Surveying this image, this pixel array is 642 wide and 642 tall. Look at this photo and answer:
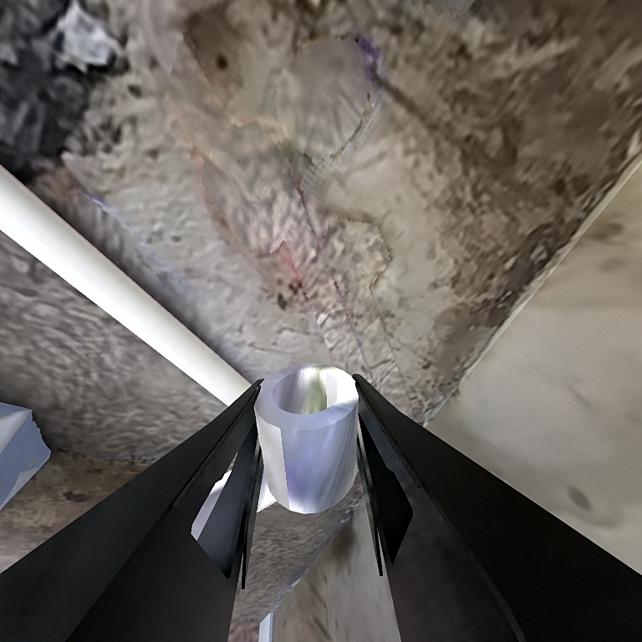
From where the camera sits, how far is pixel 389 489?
0.07 m

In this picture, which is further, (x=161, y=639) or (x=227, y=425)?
(x=227, y=425)

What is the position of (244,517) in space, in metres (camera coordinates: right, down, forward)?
(-0.027, 0.068, 0.069)

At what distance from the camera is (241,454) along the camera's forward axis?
79mm

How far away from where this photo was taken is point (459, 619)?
0.03 meters

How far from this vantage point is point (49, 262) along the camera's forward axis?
0.14 meters

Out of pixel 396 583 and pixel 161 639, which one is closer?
pixel 161 639

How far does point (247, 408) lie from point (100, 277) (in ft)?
0.55

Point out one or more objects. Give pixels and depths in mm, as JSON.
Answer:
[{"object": "small pipe", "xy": [324, 445], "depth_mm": 68}, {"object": "white pvc pipe", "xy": [133, 306], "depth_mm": 155}]

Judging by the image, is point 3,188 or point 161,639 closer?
point 161,639

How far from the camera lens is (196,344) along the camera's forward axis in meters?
0.18

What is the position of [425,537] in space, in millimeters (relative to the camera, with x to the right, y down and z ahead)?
(21, 43, 39)

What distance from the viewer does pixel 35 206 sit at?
13.2 centimetres

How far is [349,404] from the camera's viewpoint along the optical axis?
0.07 meters

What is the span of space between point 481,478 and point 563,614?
18 millimetres

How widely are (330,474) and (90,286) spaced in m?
0.20

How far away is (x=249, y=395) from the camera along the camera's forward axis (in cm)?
7.9
